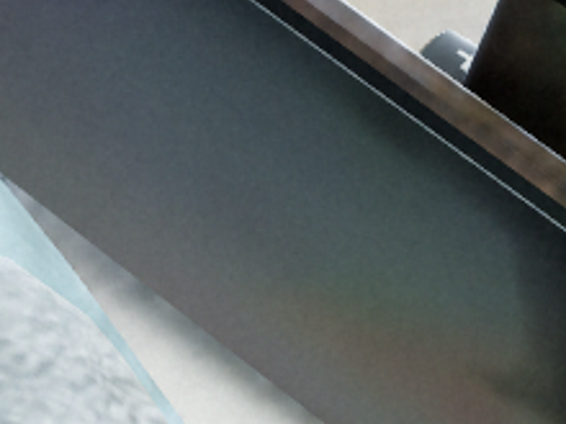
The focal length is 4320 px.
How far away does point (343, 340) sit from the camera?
587 mm

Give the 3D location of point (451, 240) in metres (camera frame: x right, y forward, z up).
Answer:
(0.022, 0.565, -0.004)

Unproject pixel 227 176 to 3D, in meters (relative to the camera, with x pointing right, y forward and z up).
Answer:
(-0.008, 0.589, 0.005)

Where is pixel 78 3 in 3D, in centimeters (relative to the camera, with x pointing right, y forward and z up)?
(-2.8, 59.5, 2.9)

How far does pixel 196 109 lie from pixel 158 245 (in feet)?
0.083

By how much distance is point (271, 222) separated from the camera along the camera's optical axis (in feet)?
1.925

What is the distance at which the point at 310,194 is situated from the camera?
580mm

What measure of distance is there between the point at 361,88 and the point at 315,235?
0.026 m

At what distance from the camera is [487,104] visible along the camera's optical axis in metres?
0.560

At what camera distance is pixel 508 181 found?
0.542 metres

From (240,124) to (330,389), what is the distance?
0.129 ft

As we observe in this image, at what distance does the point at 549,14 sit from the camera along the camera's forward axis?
1.813 ft

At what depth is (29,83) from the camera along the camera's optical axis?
23.95 inches

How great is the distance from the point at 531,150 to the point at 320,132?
0.041 meters

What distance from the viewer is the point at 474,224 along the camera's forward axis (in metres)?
0.561

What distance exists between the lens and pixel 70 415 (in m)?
0.424
